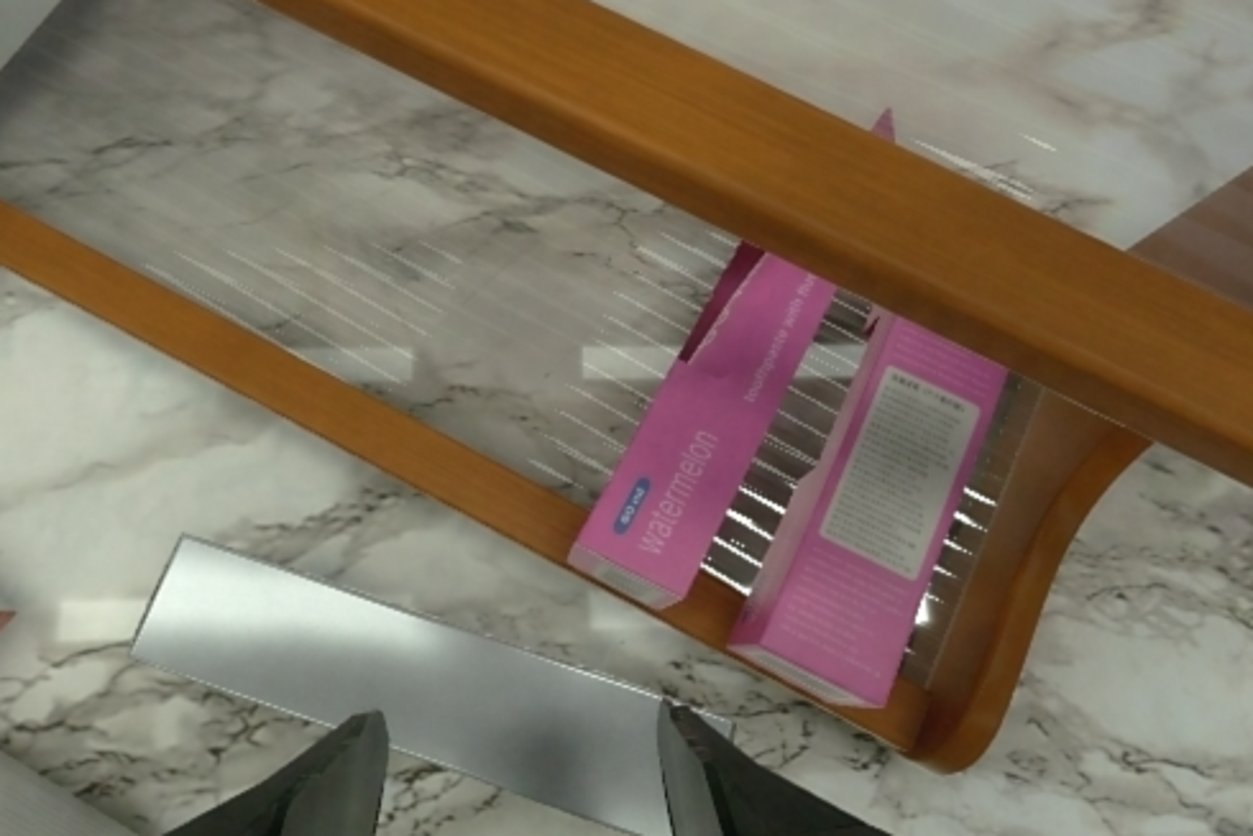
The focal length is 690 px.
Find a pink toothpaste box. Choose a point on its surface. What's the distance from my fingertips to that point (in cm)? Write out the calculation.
Where the fingertips would meet: at (522, 696), depth ≈ 13.8 cm
Pink toothpaste box: at (883, 563), depth ≈ 19.3 cm
Forward = object depth - fingertip depth = 19.3 - 13.8 = 5.5 cm
Right of the fingertips ≈ 9.8 cm
Down from the fingertips ≈ -2.1 cm
Straight-line distance = √(forward² + right² + down²) = √(5.5² + 9.8² + (-2.1)²) = 11.4 cm
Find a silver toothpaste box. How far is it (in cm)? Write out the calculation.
Pixel: (487, 706)
Opposite edges: (409, 756), (456, 623)
Apparent span = √((456 - 409)² + (756 - 623)²) = 141 px
True span ≈ 3.8 cm
Depth = focal length · true span / apparent span = 690 · 3.8 / 141 = 18.6 cm
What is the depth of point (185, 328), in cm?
23.5
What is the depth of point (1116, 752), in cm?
24.0
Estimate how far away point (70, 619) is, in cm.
23.8
